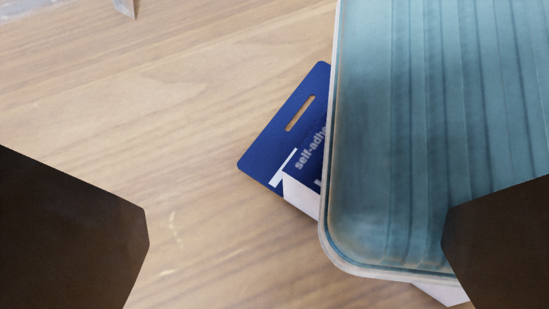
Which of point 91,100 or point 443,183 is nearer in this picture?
point 443,183

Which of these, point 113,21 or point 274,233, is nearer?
point 274,233

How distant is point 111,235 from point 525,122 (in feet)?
0.386

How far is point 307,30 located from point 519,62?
0.133m

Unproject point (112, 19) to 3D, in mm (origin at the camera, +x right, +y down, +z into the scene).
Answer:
(-98, -82, 259)

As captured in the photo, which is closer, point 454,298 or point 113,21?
point 454,298

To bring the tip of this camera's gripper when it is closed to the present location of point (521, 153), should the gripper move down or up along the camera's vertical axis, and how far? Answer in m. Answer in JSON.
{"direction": "up", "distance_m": 0.018}

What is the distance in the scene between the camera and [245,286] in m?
0.190

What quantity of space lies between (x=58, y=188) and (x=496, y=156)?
11.2cm

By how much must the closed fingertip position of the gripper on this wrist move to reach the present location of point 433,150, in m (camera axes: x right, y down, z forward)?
(0.041, -0.019, 0.017)

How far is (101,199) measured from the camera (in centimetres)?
8.0

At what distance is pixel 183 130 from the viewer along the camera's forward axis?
0.737 feet

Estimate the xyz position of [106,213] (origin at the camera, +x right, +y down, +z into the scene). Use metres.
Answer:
(-0.032, 0.011, 0.083)

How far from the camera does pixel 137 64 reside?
0.244 metres

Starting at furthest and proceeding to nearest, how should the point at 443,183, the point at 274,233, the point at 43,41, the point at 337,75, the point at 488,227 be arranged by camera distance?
the point at 43,41 → the point at 274,233 → the point at 337,75 → the point at 443,183 → the point at 488,227

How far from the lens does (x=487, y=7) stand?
14.5cm

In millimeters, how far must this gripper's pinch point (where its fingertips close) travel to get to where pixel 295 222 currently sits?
94

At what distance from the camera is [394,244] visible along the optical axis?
118 mm

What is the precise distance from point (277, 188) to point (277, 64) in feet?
0.242

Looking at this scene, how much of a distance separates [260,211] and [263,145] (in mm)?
34

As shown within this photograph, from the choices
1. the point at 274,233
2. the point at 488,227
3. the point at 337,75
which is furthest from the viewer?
the point at 274,233

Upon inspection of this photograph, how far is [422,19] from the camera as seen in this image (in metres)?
0.144

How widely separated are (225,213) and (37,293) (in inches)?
5.68

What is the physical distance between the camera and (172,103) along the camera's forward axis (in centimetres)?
23.2

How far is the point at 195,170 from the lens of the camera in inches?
8.46

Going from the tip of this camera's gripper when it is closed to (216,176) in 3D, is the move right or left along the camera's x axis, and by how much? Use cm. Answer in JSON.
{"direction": "left", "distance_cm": 3.4}

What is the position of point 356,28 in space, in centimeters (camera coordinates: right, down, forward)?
(2.8, -4.3, 14.7)
